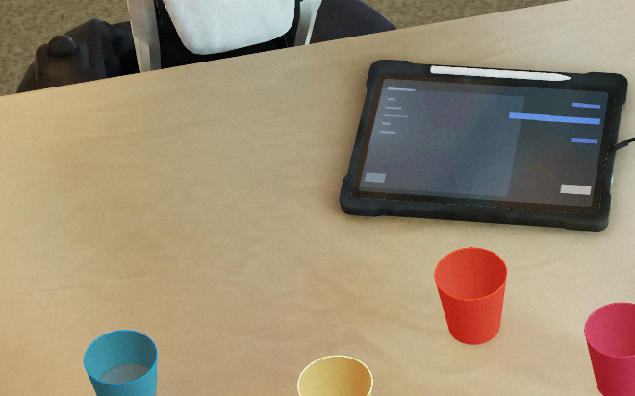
(1) What's the camera's distance to the red plastic cup at pixel (469,273)?
[a] 3.23 m
[b] 0.85 m
[c] 6.29 m
[d] 1.66 m
Solution: a
(2) What's the camera's distance to the point at (163,113)?
[a] 3.53 m
[b] 1.88 m
[c] 0.53 m
[d] 1.00 m
Solution: a
(3) What's the camera's distance to the pink plastic cup at pixel (612,341)?
[a] 11.01 m
[b] 5.90 m
[c] 3.16 m
Solution: c
(4) What's the camera's distance to the black tablet at pixel (531,164)?
[a] 3.39 m
[b] 6.14 m
Solution: a
(5) What's the camera's distance to the tablet stylus at pixel (435,70)?
[a] 2.20 m
[b] 3.52 m
Solution: b
(6) What's the camera's distance to the yellow plastic cup at pixel (348,381)?
[a] 2.08 m
[b] 3.13 m
[c] 4.72 m
[d] 7.11 m
Solution: b
(7) Need depth of the point at (144,151) from the camera.
[a] 3.49 m
[b] 14.62 m
[c] 29.92 m
[d] 7.14 m
Solution: a
